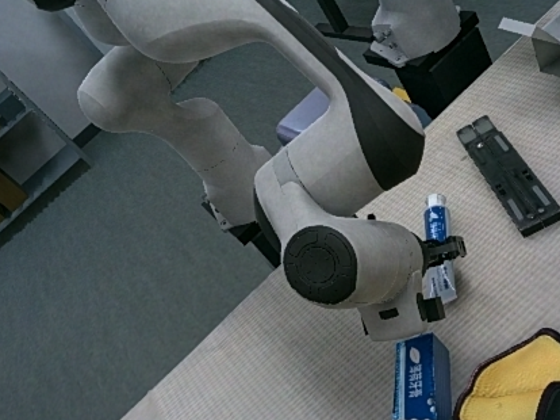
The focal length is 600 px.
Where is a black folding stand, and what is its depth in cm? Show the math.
Location: (537, 205)
Endpoints: (491, 187), (526, 164)
Apparent span = sqrt((526 - 491)^2 + (187 - 164)^2) = 42 px
Actual span: about 6.0 cm
Distance = focal length * actual span / apparent span = 600 * 6.0 / 42 = 85.7 cm
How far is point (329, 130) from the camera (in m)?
0.548
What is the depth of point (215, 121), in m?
1.043
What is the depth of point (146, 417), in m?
0.976
